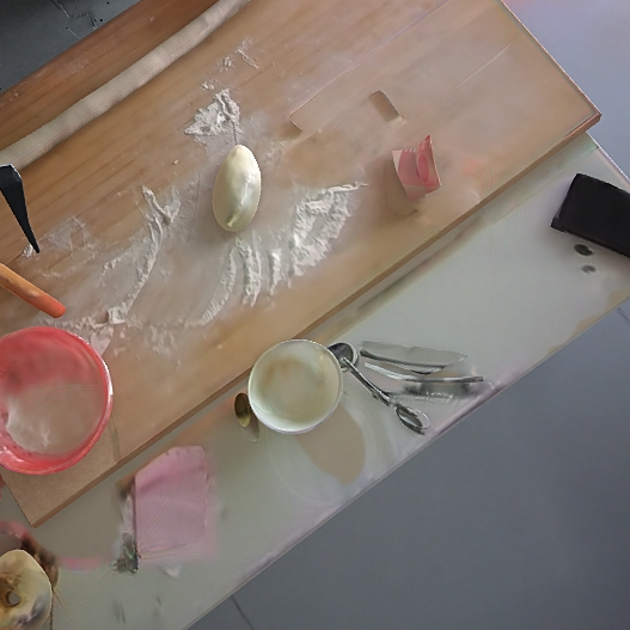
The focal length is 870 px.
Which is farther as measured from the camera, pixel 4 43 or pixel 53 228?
pixel 4 43

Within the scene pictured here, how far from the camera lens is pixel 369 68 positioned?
3.657ft

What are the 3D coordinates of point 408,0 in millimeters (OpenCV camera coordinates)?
(122, -411, 1132)

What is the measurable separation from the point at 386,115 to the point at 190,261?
1.010ft

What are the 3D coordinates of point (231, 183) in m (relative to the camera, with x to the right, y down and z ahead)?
(-0.101, -0.159, 1.050)

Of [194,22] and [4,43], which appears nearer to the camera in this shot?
[194,22]

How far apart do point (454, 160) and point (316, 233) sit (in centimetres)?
19.6

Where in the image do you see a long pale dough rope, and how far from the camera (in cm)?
(183, 40), 111.9 cm

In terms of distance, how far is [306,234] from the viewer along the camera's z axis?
107.2 cm

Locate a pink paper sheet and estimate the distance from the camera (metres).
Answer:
(167, 495), 1.028 metres

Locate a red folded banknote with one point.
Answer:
(408, 171)

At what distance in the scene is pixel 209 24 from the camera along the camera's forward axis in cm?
112.4

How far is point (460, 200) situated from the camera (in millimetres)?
1070

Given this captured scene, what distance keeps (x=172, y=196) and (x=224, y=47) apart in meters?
0.214

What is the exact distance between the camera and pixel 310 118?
1105mm

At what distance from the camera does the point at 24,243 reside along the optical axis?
3.584 ft

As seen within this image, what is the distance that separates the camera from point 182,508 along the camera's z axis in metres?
1.025

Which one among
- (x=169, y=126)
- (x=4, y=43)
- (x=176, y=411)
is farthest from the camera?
(x=4, y=43)

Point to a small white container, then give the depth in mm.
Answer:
[287,369], 1056 mm

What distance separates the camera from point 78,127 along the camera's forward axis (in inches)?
43.71

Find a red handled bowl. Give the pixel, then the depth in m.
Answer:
[38,415], 1.038 m

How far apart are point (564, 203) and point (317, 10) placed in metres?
0.408
